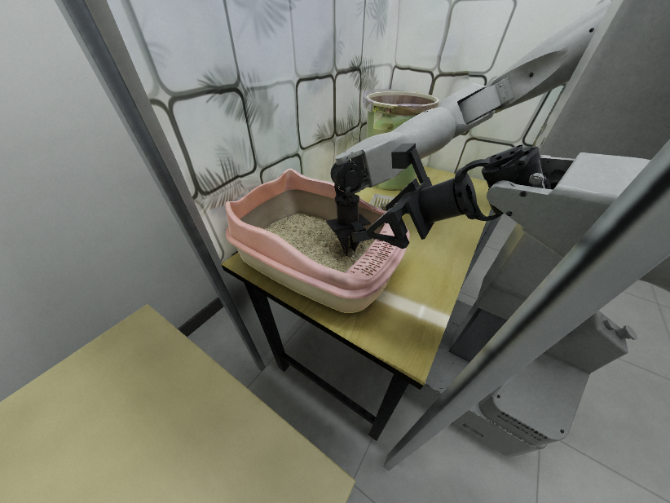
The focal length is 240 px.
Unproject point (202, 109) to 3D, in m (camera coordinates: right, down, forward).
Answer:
(-0.280, -0.294, 0.533)

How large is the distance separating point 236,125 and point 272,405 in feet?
3.70

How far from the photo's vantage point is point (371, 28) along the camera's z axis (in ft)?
3.02

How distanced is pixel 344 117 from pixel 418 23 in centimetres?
41.1

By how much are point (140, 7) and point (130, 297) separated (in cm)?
103.4

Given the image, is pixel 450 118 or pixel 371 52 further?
pixel 371 52

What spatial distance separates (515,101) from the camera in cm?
65.9

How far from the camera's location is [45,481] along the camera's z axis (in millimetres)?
353

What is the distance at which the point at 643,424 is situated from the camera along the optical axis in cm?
101.1

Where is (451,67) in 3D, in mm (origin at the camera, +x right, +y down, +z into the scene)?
(436, -680, 939)

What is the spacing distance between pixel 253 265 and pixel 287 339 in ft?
2.68

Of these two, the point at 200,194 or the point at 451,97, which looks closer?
the point at 200,194

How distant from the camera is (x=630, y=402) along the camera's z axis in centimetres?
107.7

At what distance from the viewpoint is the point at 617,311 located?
1459 mm

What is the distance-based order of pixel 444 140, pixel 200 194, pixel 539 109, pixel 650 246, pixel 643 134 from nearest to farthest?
pixel 650 246
pixel 643 134
pixel 200 194
pixel 444 140
pixel 539 109

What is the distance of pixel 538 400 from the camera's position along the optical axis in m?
0.75

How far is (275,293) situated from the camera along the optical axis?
621mm
